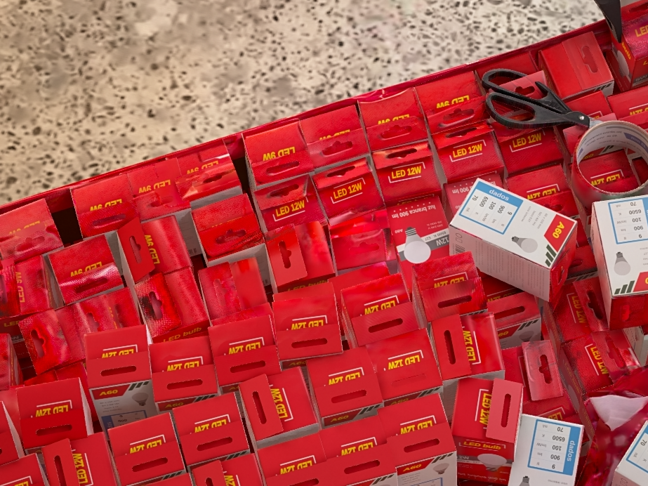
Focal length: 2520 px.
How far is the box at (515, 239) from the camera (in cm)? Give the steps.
Actual size ≈ 11.7 cm
Edges: (456, 213), (570, 264)
Size in the image = √((570 - 456)² + (264 - 213)²) = 125 px
Depth = focal length · actual size / size in the image = 2520 · 11.7 / 125 = 235.9 cm
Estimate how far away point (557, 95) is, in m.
2.50
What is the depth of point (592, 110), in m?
2.49
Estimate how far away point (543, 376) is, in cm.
236.7
